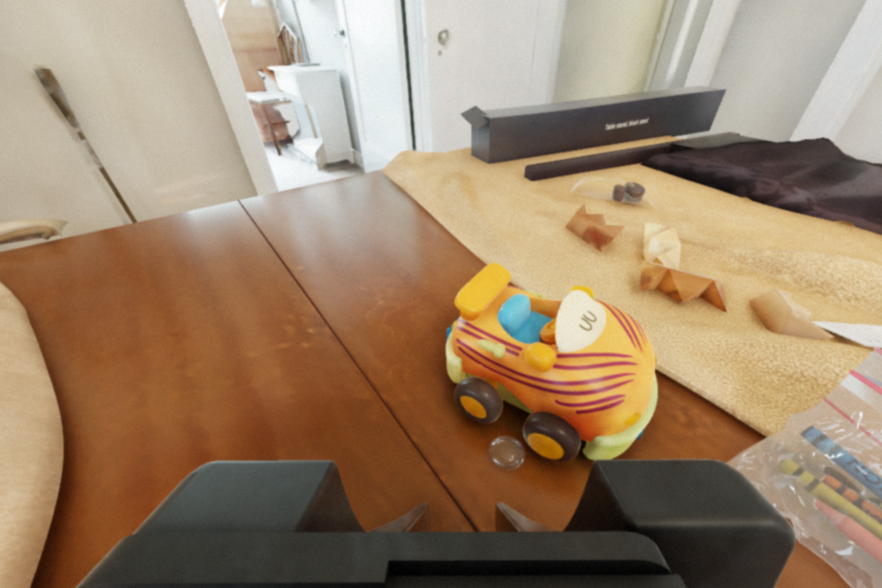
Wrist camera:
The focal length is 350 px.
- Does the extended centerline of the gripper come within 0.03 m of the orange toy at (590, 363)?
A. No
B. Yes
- A. No
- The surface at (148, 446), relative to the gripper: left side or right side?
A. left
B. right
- A. left
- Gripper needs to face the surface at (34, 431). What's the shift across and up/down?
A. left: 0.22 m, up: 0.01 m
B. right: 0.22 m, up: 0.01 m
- A. left: 0.22 m, up: 0.01 m
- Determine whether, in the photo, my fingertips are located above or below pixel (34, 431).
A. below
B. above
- A. below
